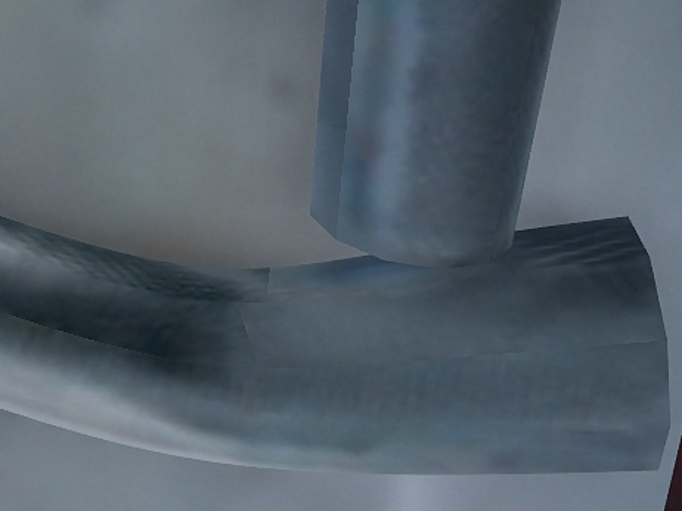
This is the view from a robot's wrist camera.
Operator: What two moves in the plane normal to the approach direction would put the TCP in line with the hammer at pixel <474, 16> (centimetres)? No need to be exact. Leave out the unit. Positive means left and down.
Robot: (-4, -2)
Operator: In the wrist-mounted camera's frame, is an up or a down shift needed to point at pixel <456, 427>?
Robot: down
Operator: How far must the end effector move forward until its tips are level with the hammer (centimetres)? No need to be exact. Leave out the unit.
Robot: 5
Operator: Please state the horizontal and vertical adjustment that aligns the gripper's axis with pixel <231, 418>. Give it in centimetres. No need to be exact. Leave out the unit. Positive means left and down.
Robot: (-1, 4)
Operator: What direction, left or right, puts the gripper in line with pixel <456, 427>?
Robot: right
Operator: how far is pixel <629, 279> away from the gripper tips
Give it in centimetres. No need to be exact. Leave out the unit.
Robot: 8
